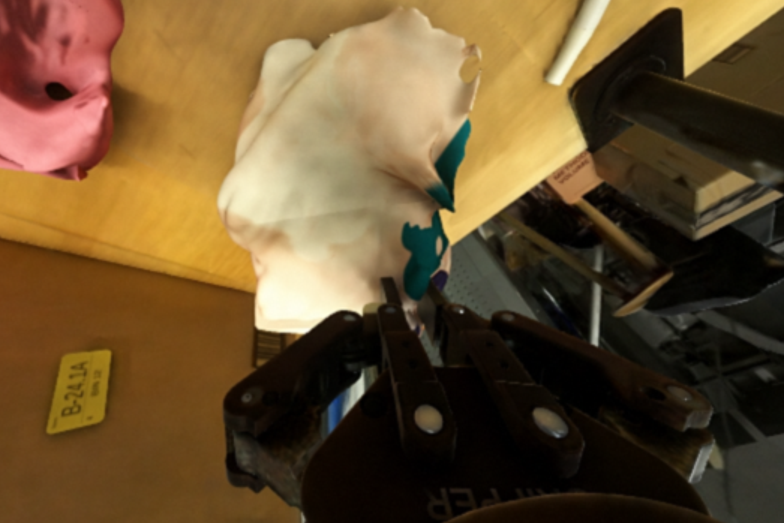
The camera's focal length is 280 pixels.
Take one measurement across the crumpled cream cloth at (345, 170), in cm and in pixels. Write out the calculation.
Actual size ≈ 12.0 cm
Opposite edges: (235, 153), (454, 187)
Apparent size = √((454 - 235)² + (187 - 153)²) = 222 px
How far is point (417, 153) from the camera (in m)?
0.127
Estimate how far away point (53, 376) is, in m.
0.187
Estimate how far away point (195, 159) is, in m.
0.208
